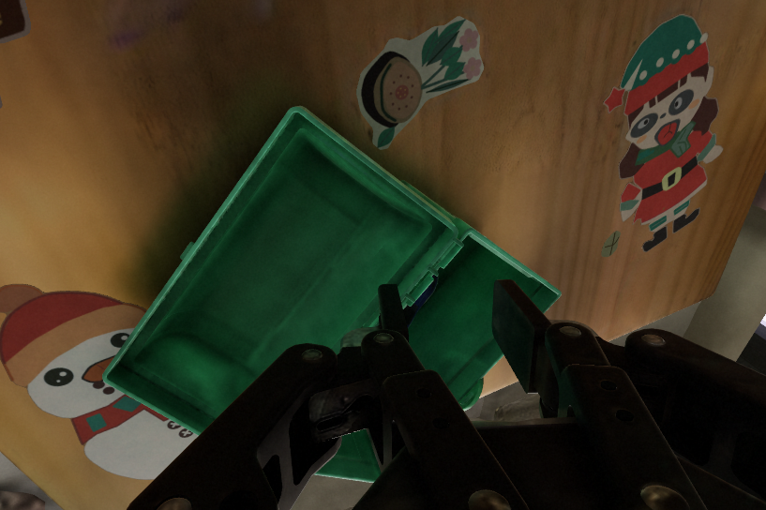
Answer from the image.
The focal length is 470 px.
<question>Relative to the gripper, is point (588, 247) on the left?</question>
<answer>no</answer>
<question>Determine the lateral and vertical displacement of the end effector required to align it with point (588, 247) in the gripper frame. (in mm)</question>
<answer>121 mm to the right, 26 mm down</answer>
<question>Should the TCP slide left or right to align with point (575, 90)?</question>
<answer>right</answer>
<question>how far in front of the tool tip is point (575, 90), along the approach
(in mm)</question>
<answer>95 mm</answer>
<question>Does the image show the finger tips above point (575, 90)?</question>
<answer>no</answer>
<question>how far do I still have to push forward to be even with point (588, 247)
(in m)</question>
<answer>0.138 m</answer>
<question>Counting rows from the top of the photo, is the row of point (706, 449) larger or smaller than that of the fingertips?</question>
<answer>larger</answer>
